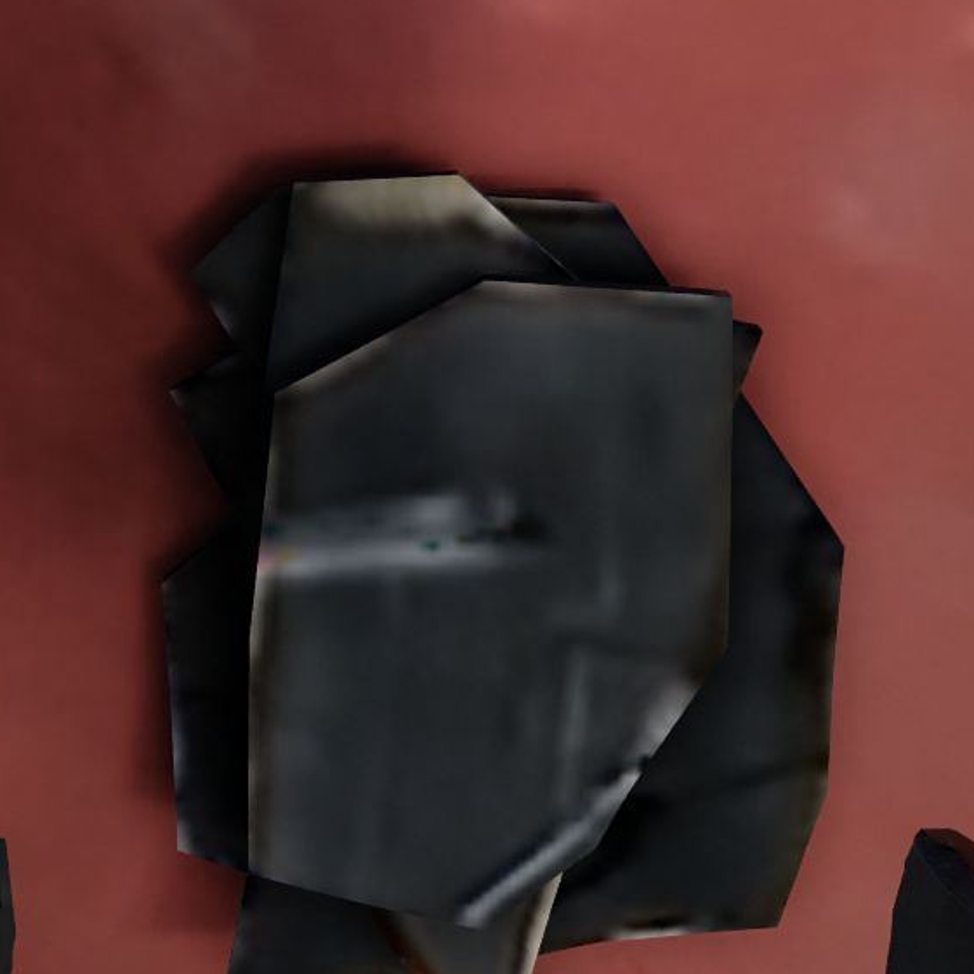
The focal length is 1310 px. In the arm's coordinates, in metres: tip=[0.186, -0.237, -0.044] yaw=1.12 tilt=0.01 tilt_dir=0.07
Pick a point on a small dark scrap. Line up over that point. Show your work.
Small dark scrap: at (457, 742)
Where the gripper would land: (437, 559)
Gap right in the image ≈ 0.003 m
Gap up in the image ≈ -0.022 m
Image right, in the arm's axes = (cos(yaw), sin(yaw)) = (cos(1.12), sin(1.12)) = (0.436, 0.900)
Image up, in the arm's axes = (-sin(yaw), cos(yaw)) = (-0.900, 0.436)
Move = gap right × image right + gap up × image up = 0.003 × (0.436, 0.900) + (-0.022) × (-0.900, 0.436) = (0.021, -0.007) m
Goal = tip + move = (0.186, -0.237) + (0.021, -0.007) = (0.207, -0.244) m
Length of the move = √(0.021² + (-0.007)²) = 0.022 m
Lined up before the move (within 0.02 m)? 0.022 ≥ 0.02, so no
